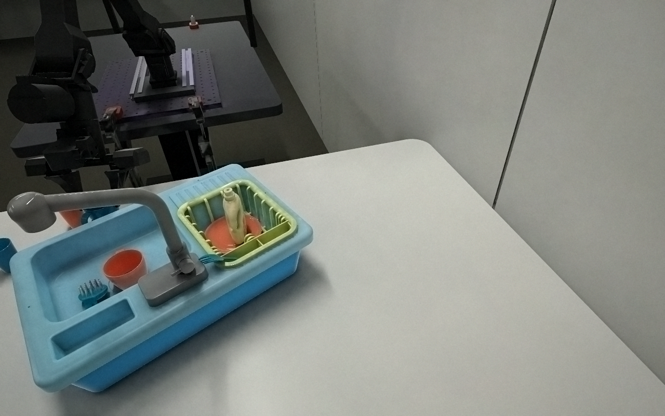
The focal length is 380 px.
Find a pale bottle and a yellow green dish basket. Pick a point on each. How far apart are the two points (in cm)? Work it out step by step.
Pale bottle: pixel (236, 210), depth ≈ 61.0 cm
Yellow green dish basket: pixel (254, 248), depth ≈ 59.0 cm
Offset in the image plane ≈ 6.7 cm
Depth offset = 61.0 - 59.0 = 2.0 cm
Total distance = sqrt(offset in the image plane^2 + depth offset^2) = sqrt(6.7^2 + 2.0^2) = 7.0 cm
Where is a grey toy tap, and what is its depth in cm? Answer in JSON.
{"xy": [156, 292], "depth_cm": 49.2}
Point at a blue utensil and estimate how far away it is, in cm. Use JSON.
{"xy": [90, 294], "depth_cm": 56.5}
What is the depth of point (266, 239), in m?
0.597
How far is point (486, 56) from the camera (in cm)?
70.2
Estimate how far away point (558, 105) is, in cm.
56.8
